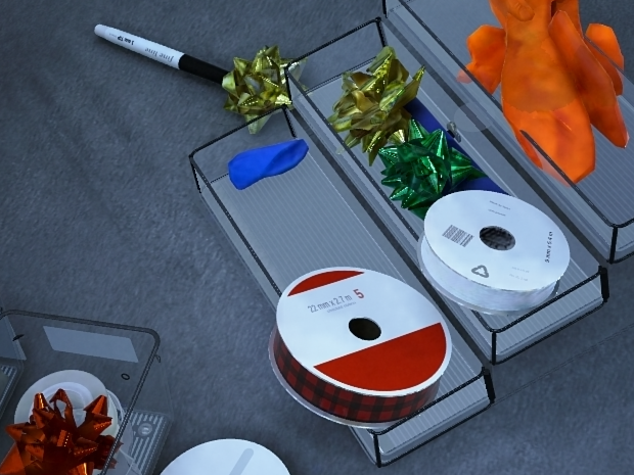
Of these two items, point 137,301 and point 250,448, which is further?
point 137,301

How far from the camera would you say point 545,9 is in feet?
2.390

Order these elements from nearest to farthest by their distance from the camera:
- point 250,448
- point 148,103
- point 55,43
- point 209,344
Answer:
point 250,448 < point 209,344 < point 148,103 < point 55,43

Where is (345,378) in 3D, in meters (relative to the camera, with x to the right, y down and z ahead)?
(0.015, 0.074, 0.659)

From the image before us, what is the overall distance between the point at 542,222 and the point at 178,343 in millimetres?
231

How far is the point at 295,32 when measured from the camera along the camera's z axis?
0.935 metres

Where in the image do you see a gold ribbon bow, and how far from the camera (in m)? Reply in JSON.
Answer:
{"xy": [381, 102], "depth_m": 0.760}

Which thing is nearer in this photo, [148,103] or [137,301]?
[137,301]

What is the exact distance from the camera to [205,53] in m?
0.936

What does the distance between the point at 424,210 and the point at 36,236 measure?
10.85 inches

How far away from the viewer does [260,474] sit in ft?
2.244

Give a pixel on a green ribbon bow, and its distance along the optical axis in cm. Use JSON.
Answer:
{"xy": [408, 178], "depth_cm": 75.5}

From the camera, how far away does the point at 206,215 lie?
0.836 m

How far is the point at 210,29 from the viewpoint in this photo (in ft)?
3.129

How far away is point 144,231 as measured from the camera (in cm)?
83.8

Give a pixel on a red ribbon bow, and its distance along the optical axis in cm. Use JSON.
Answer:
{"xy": [50, 437], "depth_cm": 67.7}

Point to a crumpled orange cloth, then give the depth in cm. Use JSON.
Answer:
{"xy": [534, 74], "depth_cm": 69.9}

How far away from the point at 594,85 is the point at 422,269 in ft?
0.453

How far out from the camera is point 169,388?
0.749 meters

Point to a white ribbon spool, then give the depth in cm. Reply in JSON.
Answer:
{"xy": [482, 252], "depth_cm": 67.4}

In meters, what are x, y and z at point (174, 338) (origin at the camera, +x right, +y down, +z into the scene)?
(-0.086, 0.061, 0.771)

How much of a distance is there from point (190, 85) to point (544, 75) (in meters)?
0.310
